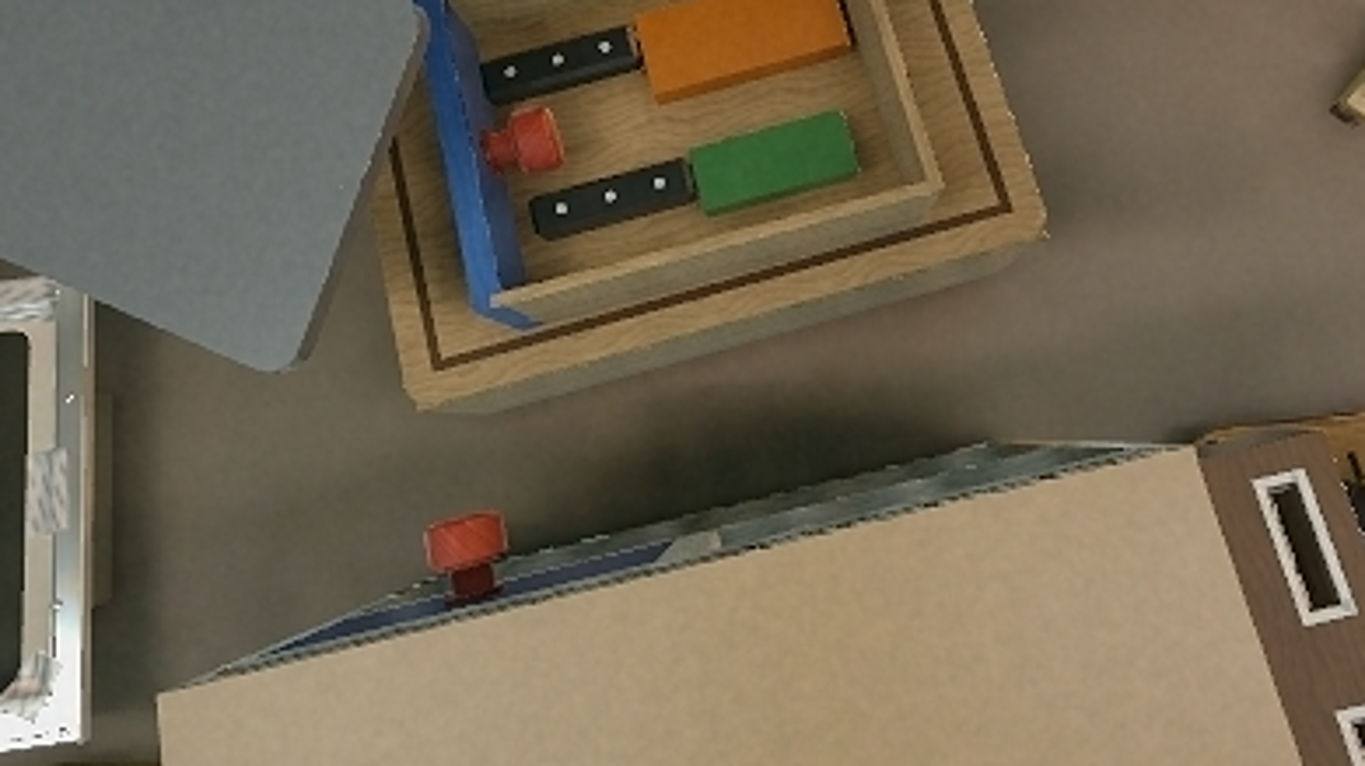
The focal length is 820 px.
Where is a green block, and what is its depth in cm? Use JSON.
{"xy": [778, 176], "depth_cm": 40.1}
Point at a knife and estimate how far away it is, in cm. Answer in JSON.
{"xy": [600, 208], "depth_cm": 40.3}
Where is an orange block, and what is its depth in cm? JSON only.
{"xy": [666, 36], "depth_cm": 41.8}
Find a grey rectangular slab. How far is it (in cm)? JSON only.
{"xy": [253, 155], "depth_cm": 33.7}
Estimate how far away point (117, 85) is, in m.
0.35
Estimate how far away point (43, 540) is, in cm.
50.8
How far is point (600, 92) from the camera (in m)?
0.43
